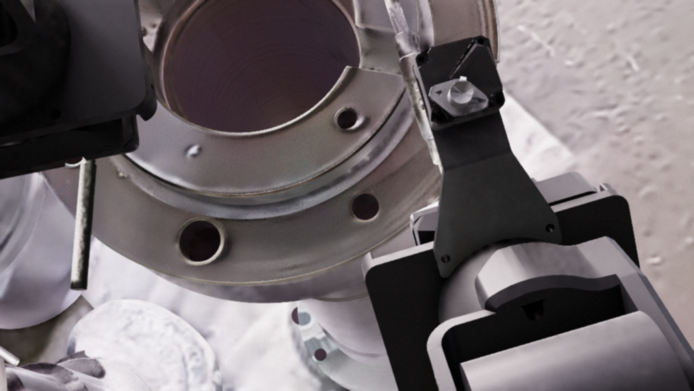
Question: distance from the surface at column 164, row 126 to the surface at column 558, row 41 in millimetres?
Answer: 1146

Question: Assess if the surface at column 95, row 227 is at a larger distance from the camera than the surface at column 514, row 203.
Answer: yes

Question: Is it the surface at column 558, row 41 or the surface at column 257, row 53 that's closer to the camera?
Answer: surface at column 257, row 53

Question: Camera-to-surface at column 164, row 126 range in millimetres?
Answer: 505

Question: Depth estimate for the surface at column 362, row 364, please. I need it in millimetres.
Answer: 1382

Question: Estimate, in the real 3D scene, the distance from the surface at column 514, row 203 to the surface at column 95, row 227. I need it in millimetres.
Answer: 262

